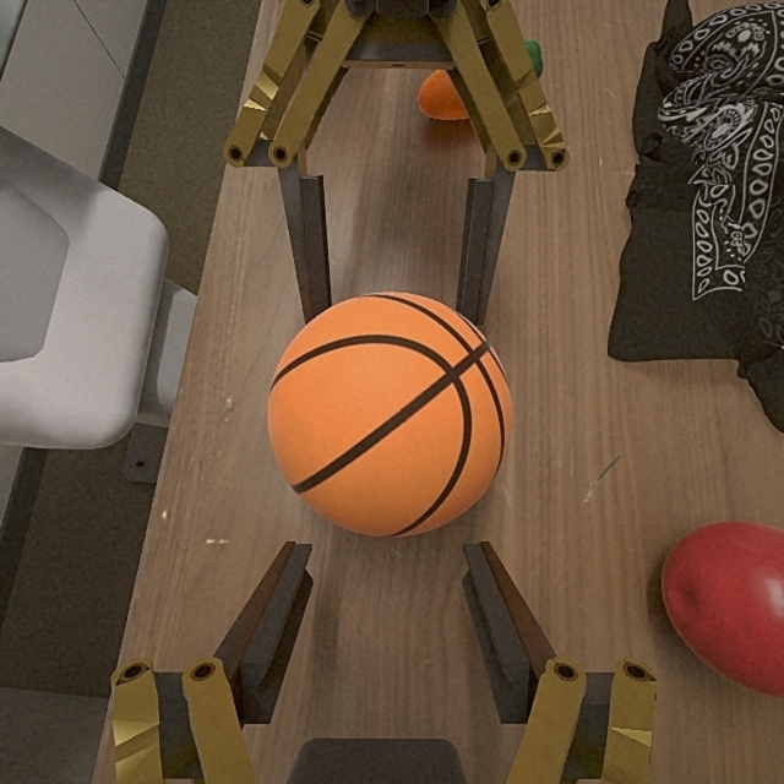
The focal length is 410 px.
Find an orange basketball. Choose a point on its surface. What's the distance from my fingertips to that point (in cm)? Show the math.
Where the fingertips would meet: pixel (387, 555), depth ≈ 19.3 cm
Orange basketball: pixel (353, 387), depth ≈ 14.8 cm
Forward = object depth − fingertip depth = 14.8 − 19.3 = -4.5 cm
Right of the fingertips ≈ -1.2 cm
Down from the fingertips ≈ -7.8 cm
Distance = √(forward² + right² + down²) = √((-4.5)² + (-1.2)² + (-7.8)²) = 9.1 cm
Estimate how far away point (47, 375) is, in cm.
41.9
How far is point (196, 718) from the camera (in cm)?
9.4
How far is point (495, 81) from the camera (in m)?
0.179
